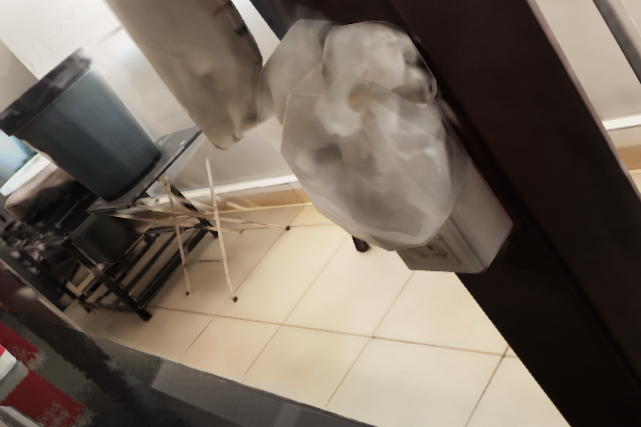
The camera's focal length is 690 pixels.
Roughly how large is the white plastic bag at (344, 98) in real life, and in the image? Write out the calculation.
True size ≈ 14.2 cm
Edge pixels: (291, 26), (440, 227)
Apparent size = sqrt((440 - 291)^2 + (227 - 26)^2) = 250 px
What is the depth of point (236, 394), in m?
1.22
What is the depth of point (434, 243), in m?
0.41
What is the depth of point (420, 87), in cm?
35.1
